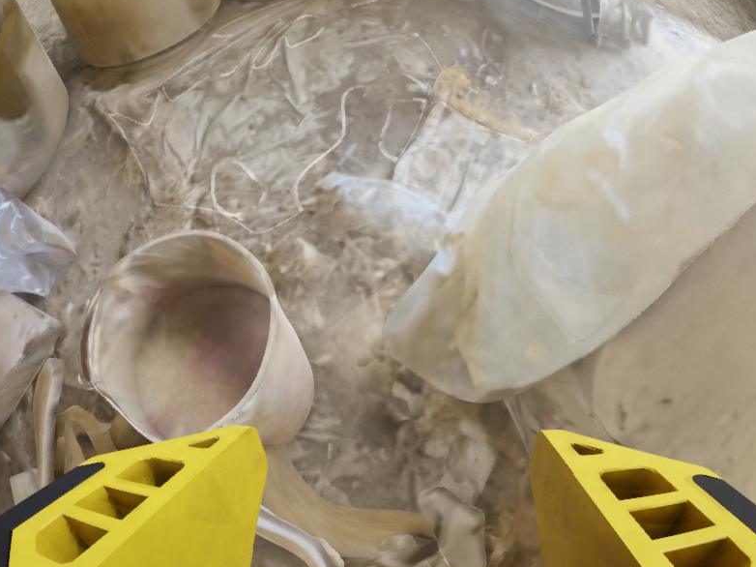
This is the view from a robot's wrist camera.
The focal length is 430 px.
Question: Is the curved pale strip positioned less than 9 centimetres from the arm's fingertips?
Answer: no

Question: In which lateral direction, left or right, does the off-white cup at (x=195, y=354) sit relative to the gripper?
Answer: left

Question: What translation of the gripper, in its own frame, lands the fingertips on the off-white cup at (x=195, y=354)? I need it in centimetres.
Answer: left 18.7 centimetres, down 11.6 centimetres, forward 19.8 centimetres

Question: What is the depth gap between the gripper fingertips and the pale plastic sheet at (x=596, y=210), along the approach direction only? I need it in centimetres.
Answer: approx. 22.1 centimetres

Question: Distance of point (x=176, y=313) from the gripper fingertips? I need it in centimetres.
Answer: approx. 32.5 centimetres

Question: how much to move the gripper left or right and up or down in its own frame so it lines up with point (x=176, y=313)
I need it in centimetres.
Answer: left 21.5 centimetres, down 9.1 centimetres

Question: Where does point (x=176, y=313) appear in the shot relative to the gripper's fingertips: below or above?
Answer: above

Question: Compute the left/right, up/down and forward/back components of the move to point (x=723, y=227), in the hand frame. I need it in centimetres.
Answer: right 17.9 centimetres, up 1.5 centimetres, forward 13.7 centimetres

